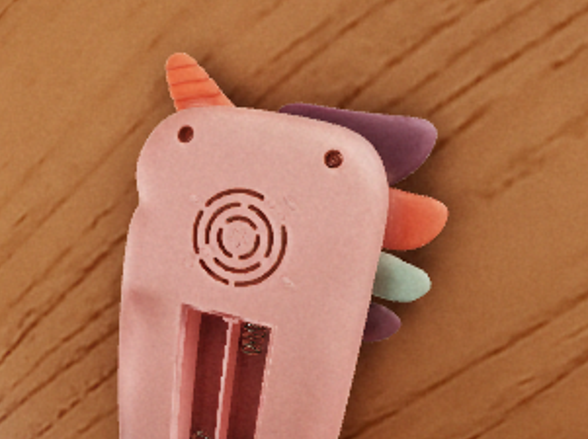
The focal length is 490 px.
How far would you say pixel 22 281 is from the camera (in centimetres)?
16.0

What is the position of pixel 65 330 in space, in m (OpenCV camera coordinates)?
(-0.081, 0.036, 0.158)

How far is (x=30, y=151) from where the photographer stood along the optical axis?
0.155 metres

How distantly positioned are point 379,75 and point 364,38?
0.012 meters

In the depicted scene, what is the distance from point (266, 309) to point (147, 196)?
42 millimetres

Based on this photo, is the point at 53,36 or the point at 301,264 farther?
the point at 53,36

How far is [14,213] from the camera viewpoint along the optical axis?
0.158 meters

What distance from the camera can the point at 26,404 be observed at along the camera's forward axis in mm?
166

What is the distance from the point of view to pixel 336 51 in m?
0.134

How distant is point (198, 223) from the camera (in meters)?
0.121

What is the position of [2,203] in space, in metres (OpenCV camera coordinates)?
(-0.106, -0.010, 0.159)

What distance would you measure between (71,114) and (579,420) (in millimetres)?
192

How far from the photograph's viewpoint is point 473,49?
12.6cm

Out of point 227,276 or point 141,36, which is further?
point 141,36

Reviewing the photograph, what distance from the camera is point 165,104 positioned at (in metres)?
0.144

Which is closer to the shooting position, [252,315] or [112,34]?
[252,315]

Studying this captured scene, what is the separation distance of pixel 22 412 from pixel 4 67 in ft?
0.431
